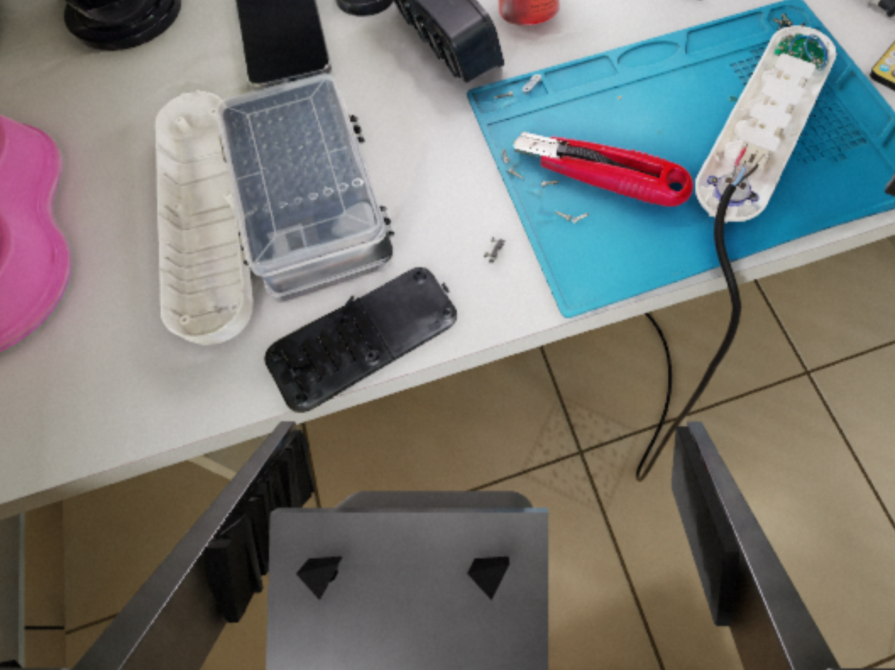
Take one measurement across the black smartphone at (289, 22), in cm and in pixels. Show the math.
Actual size ≈ 7.1 cm
Opposite edges: (240, 35), (319, 16)
Size in the image = √((319 − 240)² + (35 − 16)²) = 81 px
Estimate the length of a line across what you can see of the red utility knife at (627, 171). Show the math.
Actual size ≈ 14.3 cm
Opposite edges: (517, 137), (691, 191)
Size in the image = √((691 − 517)² + (191 − 137)²) = 182 px
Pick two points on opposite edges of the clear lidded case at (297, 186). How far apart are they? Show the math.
Actual size ≈ 9.4 cm
Opposite edges: (235, 206), (366, 164)
Size in the image = √((366 − 235)² + (206 − 164)²) = 138 px
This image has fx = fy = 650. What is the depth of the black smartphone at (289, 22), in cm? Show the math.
Depth = focal length × actual size ÷ size in the image = 650 × 7.1 ÷ 81 = 57.0 cm
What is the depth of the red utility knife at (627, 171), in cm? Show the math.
Depth = focal length × actual size ÷ size in the image = 650 × 14.3 ÷ 182 = 51.1 cm
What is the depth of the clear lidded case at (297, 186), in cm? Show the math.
Depth = focal length × actual size ÷ size in the image = 650 × 9.4 ÷ 138 = 44.3 cm
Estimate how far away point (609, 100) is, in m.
0.547
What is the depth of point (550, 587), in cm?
108.8
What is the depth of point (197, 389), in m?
0.442
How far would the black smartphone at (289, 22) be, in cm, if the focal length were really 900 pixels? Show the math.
Depth = focal length × actual size ÷ size in the image = 900 × 7.1 ÷ 81 = 78.9 cm
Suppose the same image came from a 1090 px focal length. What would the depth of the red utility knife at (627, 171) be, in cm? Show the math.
Depth = focal length × actual size ÷ size in the image = 1090 × 14.3 ÷ 182 = 85.6 cm
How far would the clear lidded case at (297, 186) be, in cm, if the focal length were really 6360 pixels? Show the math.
Depth = focal length × actual size ÷ size in the image = 6360 × 9.4 ÷ 138 = 433.2 cm
